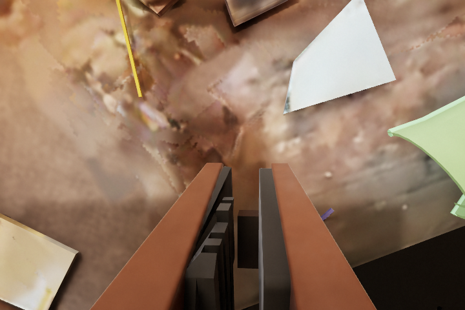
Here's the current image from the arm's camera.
Given the gripper's current pointing direction, how far ahead of the fingertips is the flat four-sided scrap located at 322,70? Reply in plain English.
The along-axis distance from the fingertips to the flat four-sided scrap located at 322,70 works out to 3.6 cm.

Using the camera on my hand, how far up or down is the flat four-sided scrap located at 322,70 from where I point? Reply in plain English.
In end-effector coordinates, the vertical delta from the gripper's pointing axis to the flat four-sided scrap located at 322,70 is 3.6 cm up.

I need to line up with the flat four-sided scrap located at 322,70. How far sideways? Reply in plain English.
The arm's lateral step to align the jaws with the flat four-sided scrap located at 322,70 is 2.6 cm to the right.

